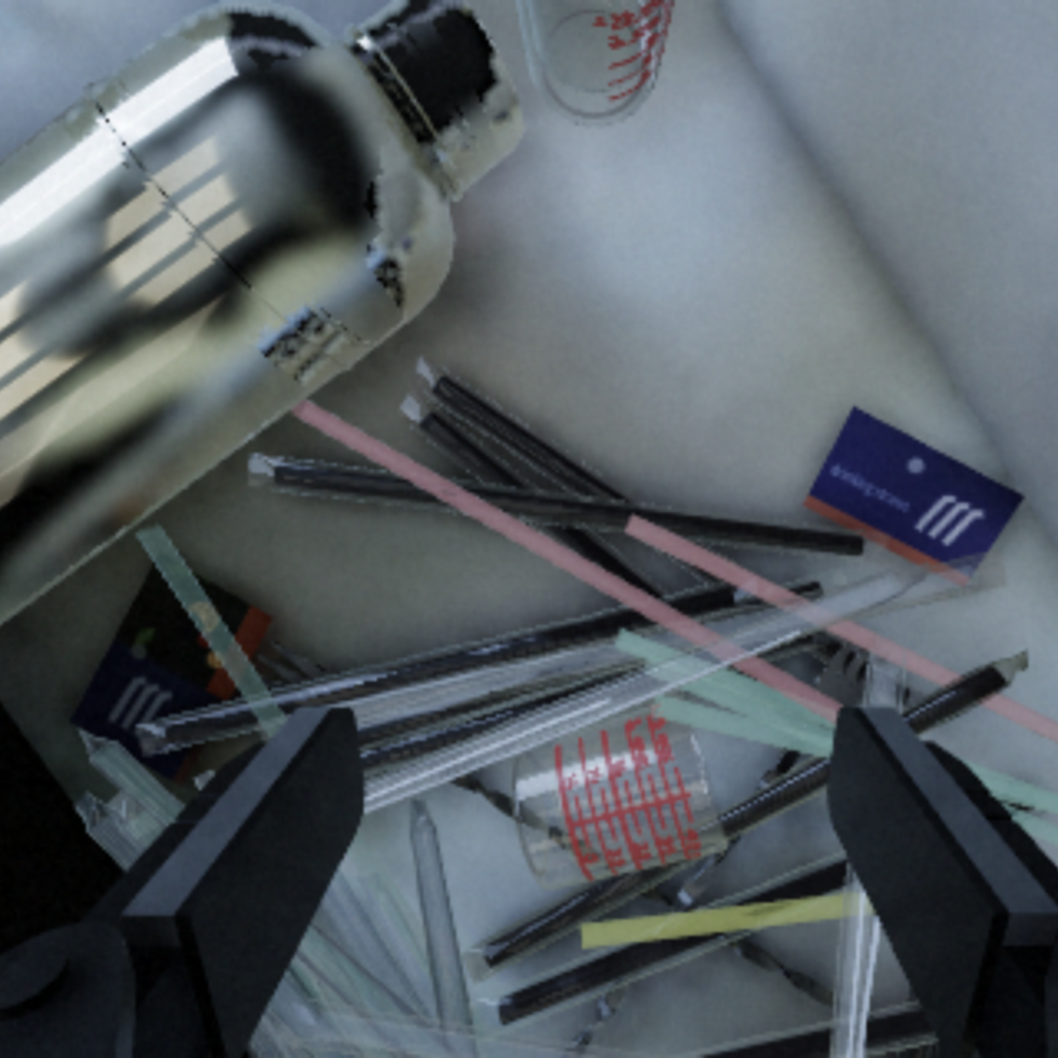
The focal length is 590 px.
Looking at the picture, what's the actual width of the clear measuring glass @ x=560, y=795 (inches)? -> That'd be about 2.0 inches.
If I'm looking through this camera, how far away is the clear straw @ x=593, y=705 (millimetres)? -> About 161 millimetres.
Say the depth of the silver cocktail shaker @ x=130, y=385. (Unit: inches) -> I'd estimate 4.9 inches.
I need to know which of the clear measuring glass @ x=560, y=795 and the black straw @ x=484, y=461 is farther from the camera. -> The black straw, I'd say.
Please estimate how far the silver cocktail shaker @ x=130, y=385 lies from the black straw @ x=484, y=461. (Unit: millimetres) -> It's about 85 millimetres.
